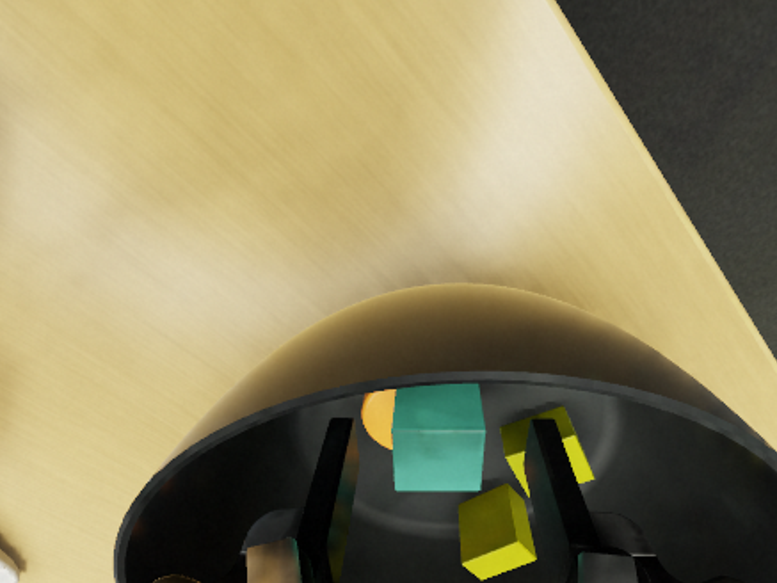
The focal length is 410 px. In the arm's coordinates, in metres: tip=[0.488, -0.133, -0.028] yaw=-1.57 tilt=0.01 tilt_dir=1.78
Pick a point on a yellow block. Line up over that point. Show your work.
Yellow block: at (491, 512)
Where the gripper would land: (440, 396)
Error right in the picture ≈ 0.022 m
Error up in the picture ≈ -0.063 m
Picture right, in the arm's axes = (cos(yaw), sin(yaw)) = (cos(-1.57), sin(-1.57)) = (0.001, -1.000)
Picture up, in the arm's axes = (-sin(yaw), cos(yaw)) = (1.000, 0.001)
Move = error right · picture right + error up · picture up = 0.022 · (0.001, -1.000) + (-0.063) · (1.000, 0.001) = (-0.063, -0.022) m
Target = tip + move = (0.488, -0.133) + (-0.063, -0.022) = (0.425, -0.155) m
Distance to move = √((-0.063)² + (-0.022)²) = 0.067 m
Lined up already (within 0.02 m)? 0.067 ≥ 0.02, so no
